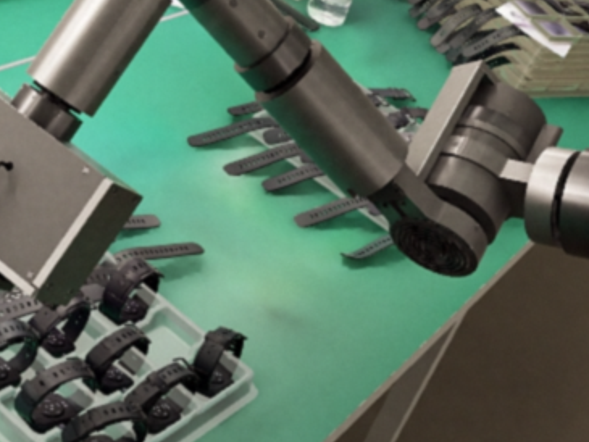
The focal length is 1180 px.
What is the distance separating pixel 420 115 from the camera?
161.9 cm

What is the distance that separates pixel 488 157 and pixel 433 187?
0.047 meters

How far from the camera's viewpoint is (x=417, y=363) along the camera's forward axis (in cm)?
186.5

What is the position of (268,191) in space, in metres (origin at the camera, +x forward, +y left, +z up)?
(1.385, 0.030, 0.035)

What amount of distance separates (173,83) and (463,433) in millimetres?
1104

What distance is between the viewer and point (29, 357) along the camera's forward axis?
1038 mm

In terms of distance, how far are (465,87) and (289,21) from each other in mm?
175

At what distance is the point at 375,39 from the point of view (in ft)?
5.943

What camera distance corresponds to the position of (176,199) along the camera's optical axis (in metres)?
1.322

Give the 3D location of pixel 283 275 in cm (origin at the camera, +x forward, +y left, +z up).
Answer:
(127.6, 1.2, -5.8)

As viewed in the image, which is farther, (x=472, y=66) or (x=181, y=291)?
(x=181, y=291)

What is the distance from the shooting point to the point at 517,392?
97.02 inches

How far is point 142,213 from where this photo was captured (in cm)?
128.1

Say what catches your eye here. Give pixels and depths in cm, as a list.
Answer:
- clear work tray (191, 426): 104.1 cm
- stacked trays (489, 8): 180.5 cm

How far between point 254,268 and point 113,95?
1.057 feet

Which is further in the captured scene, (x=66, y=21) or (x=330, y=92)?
(x=330, y=92)

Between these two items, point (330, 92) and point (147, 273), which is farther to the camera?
point (147, 273)

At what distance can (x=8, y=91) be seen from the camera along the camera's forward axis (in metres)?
1.383
